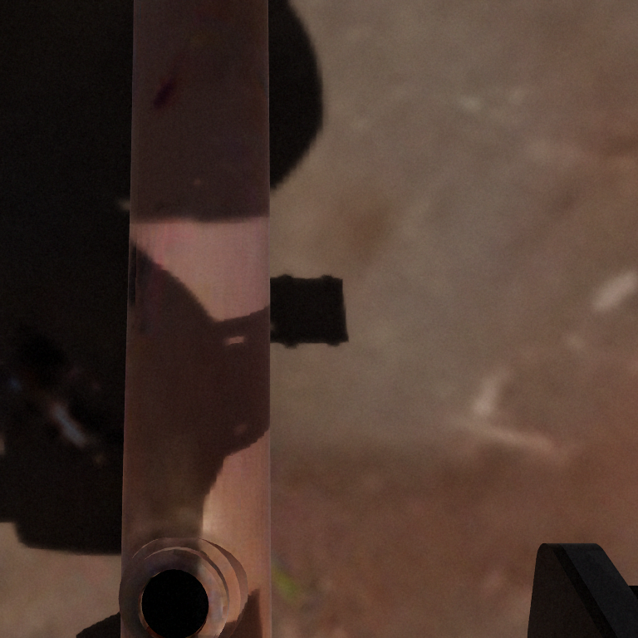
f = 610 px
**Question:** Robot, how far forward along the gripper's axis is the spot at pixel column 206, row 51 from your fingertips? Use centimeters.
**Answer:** About 11.3 cm.

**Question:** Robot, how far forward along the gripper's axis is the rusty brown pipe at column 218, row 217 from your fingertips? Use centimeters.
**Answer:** About 9.5 cm.

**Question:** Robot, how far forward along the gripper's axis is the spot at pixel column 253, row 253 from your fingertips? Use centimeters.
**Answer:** About 9.8 cm.

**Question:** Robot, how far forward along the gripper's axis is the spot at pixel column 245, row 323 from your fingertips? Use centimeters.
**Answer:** About 8.8 cm.

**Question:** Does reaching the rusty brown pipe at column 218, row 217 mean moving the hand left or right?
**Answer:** Hmm, left.

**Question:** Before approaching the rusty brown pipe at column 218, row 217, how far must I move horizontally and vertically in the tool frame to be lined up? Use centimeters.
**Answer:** Go 1.6 cm left and 4.1 cm up.

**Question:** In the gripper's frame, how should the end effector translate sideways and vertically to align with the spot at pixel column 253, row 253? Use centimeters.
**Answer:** Go 0.7 cm left and 3.0 cm up.

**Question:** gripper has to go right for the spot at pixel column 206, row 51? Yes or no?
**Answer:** No

